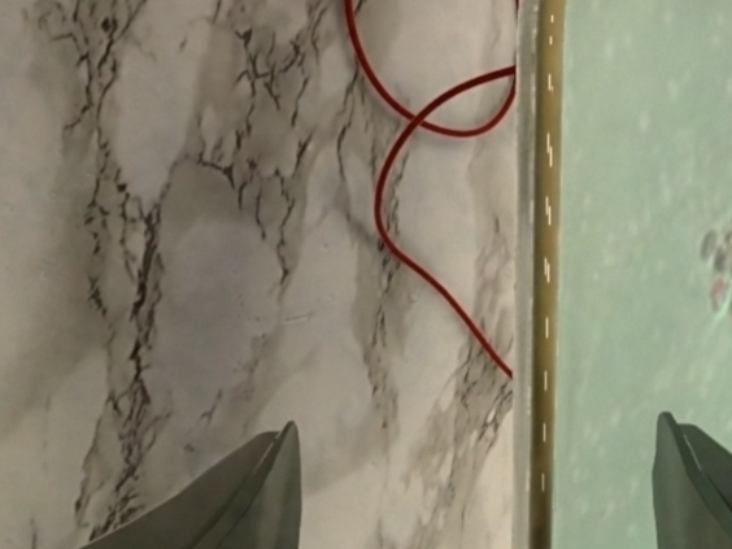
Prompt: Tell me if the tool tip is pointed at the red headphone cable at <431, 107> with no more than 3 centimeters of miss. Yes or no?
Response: no

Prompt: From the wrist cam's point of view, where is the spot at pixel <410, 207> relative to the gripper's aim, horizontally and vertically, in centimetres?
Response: 2.4 centimeters left, then 2.6 centimeters up

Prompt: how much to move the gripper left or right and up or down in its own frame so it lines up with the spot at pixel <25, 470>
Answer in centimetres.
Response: 12.8 centimeters left, then 4.1 centimeters down

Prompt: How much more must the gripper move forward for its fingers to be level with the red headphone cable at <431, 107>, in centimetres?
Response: around 19.0 centimeters

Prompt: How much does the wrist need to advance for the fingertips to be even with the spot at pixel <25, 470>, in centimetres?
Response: around 14.5 centimeters

